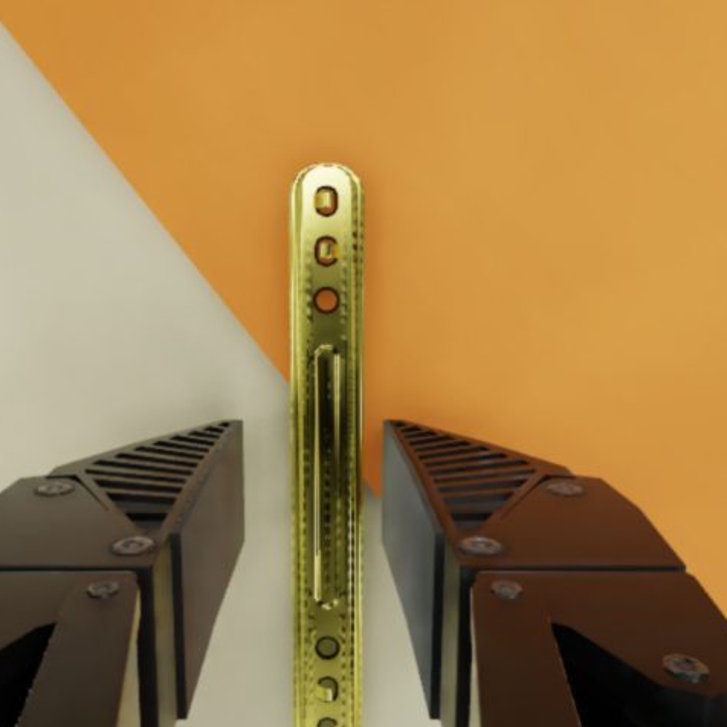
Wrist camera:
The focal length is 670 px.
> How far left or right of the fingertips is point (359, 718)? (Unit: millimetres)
Right by 11 millimetres.
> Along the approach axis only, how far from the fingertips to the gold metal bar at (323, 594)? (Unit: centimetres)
0.7 centimetres.
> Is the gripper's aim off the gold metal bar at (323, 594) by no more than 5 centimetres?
Yes.
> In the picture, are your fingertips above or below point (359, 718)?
Above.
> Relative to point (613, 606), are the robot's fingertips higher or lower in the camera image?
Higher.
